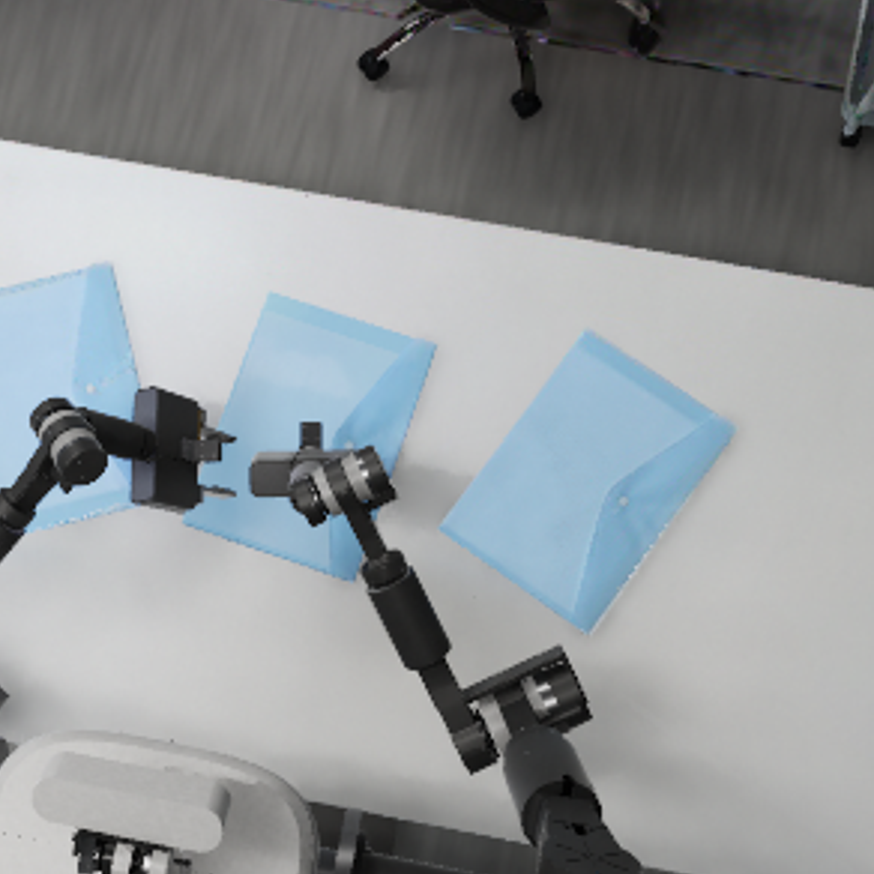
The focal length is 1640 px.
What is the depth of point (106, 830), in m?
1.31
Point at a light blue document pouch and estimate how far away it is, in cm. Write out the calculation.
Pixel: (654, 438)
Edge pixels: (513, 583), (661, 375)
Size in the image = √((661 − 513)² + (583 − 375)²) = 255 px
Real size ≈ 34.0 cm
Distance from the camera = focal length × real size / size in the image = 1640 × 34.0 / 255 = 218.7 cm
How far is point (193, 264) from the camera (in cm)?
220.7
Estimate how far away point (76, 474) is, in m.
1.87
